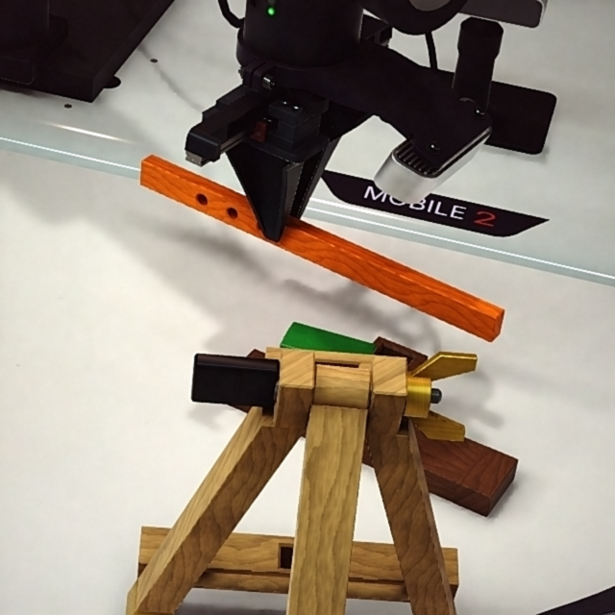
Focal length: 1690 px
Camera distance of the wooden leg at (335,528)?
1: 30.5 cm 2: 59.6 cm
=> 2
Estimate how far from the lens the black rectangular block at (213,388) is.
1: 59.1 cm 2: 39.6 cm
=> 1
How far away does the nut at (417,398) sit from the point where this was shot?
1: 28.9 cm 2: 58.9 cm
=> 2
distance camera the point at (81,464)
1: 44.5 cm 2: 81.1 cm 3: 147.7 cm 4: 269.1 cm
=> 2
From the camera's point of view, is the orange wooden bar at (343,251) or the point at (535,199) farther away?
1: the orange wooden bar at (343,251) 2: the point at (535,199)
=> 2
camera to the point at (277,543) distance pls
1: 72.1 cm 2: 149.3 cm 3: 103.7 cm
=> 1
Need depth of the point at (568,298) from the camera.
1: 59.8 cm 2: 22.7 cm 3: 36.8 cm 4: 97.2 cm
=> 4
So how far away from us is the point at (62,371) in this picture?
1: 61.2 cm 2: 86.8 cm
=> 2
